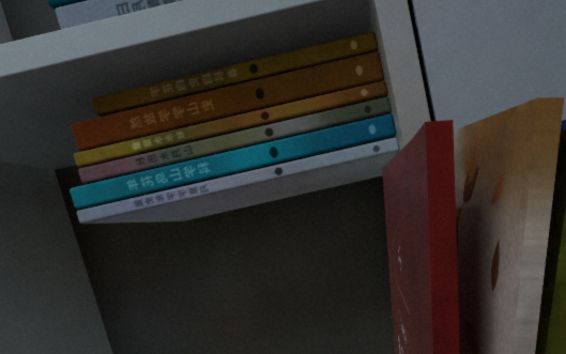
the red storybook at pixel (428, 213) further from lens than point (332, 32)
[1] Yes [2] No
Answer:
[2]
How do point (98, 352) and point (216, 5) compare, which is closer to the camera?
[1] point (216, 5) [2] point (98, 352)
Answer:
[1]
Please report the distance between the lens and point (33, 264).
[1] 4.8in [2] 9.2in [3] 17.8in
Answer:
[3]
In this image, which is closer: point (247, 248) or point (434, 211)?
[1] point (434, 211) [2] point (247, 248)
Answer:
[1]
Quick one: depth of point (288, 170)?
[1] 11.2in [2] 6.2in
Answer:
[1]
